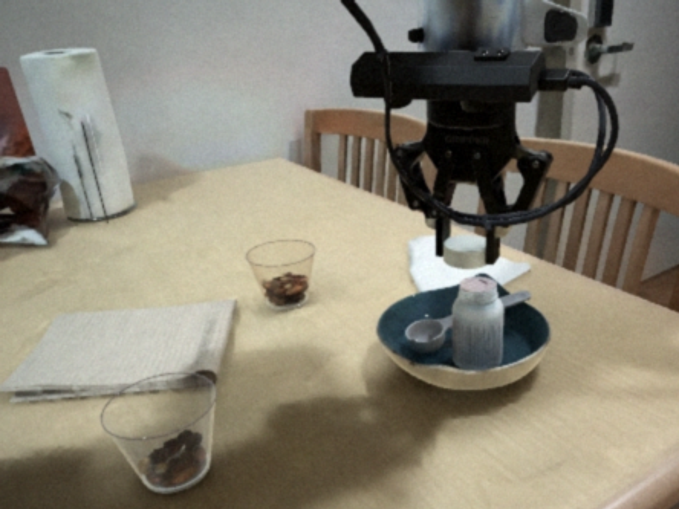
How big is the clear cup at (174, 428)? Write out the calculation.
Real size ≈ 9.6 cm
Edge pixels: (140, 380), (206, 472)
Size in pixels = √((206 - 140)² + (472 - 380)²) = 113 px
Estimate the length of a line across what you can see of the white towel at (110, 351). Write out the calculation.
Real size ≈ 22.2 cm
Edge pixels: (24, 359), (227, 341)
Size in pixels = √((227 - 24)² + (359 - 341)²) = 204 px
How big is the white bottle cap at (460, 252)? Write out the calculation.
Real size ≈ 3.7 cm
Edge pixels: (443, 252), (484, 252)
Size in pixels = 484 - 443 = 41 px
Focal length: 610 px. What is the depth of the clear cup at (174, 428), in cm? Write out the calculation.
Depth = focal length × real size / size in pixels = 610 × 9.6 / 113 = 51.8 cm
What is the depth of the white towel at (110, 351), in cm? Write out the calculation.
Depth = focal length × real size / size in pixels = 610 × 22.2 / 204 = 66.4 cm
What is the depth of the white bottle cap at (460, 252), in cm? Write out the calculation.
Depth = focal length × real size / size in pixels = 610 × 3.7 / 41 = 55.0 cm
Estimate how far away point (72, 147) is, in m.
1.073
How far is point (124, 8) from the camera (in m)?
1.342
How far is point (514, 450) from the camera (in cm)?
51.3
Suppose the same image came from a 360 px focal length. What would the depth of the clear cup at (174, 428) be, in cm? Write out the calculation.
Depth = focal length × real size / size in pixels = 360 × 9.6 / 113 = 30.6 cm
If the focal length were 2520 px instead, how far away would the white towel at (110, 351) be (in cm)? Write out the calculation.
Depth = focal length × real size / size in pixels = 2520 × 22.2 / 204 = 274.2 cm
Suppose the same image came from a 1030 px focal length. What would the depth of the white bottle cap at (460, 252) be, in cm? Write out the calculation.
Depth = focal length × real size / size in pixels = 1030 × 3.7 / 41 = 93.0 cm
